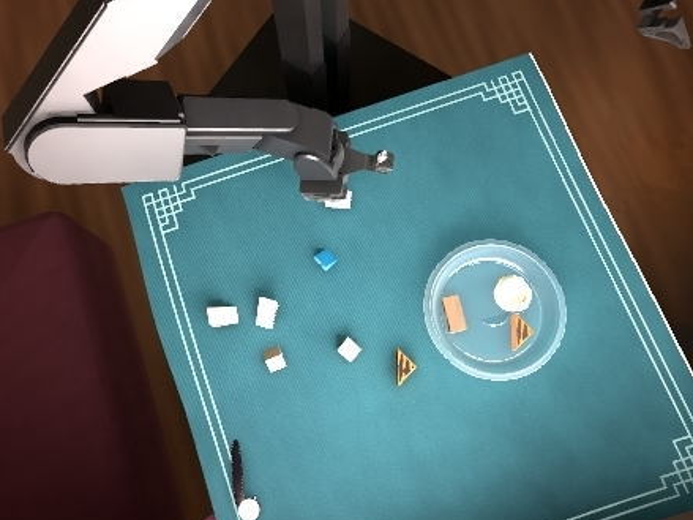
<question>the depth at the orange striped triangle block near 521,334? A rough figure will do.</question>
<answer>0.98 m</answer>
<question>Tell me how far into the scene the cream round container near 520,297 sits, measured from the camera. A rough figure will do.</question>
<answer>1.01 m</answer>
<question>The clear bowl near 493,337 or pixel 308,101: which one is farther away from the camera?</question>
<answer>pixel 308,101</answer>
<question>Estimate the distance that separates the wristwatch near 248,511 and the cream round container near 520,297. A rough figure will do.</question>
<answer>0.56 m</answer>
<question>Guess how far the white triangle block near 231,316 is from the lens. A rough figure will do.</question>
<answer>1.01 m</answer>
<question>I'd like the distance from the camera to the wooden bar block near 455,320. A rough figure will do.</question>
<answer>1.00 m</answer>
